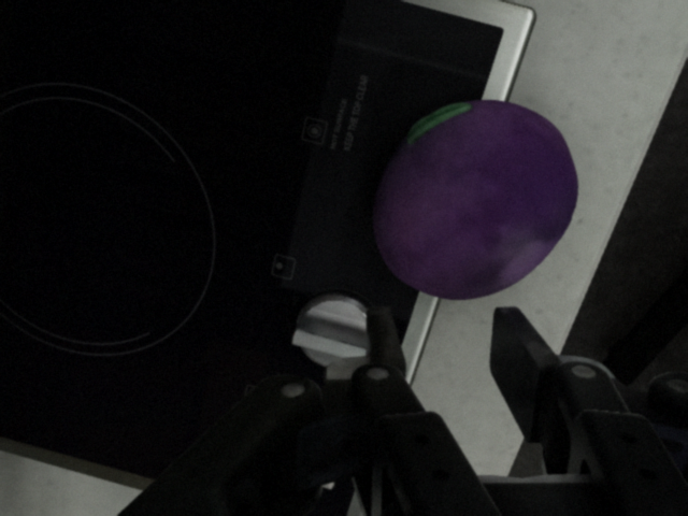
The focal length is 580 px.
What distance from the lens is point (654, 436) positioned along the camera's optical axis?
0.10 meters

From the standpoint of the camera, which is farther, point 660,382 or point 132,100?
point 132,100

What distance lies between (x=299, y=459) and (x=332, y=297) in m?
0.17

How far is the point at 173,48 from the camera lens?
25.9cm

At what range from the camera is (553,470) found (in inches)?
5.09

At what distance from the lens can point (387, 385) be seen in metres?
0.12

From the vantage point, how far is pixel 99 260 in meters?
0.30

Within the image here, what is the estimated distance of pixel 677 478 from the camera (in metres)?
0.09

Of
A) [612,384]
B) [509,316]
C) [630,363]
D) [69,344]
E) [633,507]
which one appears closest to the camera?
[633,507]

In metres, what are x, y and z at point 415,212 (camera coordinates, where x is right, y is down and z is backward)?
(0.026, -0.017, -0.212)

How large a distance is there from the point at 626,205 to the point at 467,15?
3.325 ft

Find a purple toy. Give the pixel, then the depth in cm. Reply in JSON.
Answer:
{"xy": [505, 205], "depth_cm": 20.3}

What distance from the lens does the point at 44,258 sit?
29.9cm

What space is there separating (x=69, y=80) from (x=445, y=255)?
192 mm

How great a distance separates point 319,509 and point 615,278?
40.11 inches

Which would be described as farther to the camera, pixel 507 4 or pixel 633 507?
pixel 507 4

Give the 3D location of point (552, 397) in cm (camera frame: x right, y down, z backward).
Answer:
(4.7, 3.1, -12.9)

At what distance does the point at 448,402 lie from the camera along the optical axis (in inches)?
12.11
